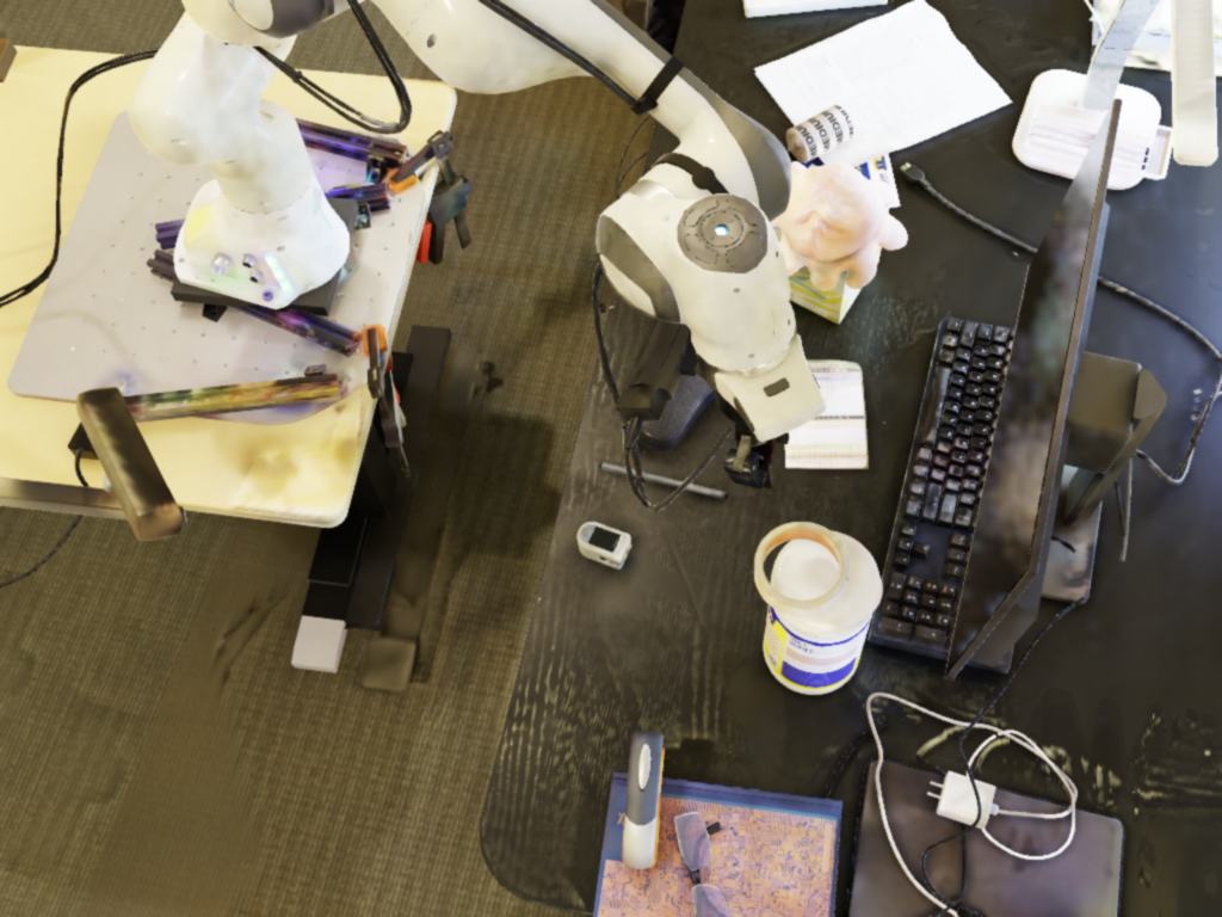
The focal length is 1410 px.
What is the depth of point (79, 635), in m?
2.428
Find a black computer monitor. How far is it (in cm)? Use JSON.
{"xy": [1036, 451], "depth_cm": 131.0}
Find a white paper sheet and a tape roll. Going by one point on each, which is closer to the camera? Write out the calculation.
White paper sheet: pixel (940, 87), depth ≈ 196.2 cm
Tape roll: pixel (778, 537), depth ≈ 140.8 cm
Comparison: 140.8 < 196.2
Closer to the camera: tape roll
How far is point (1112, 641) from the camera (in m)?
1.579
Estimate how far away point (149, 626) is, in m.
2.430
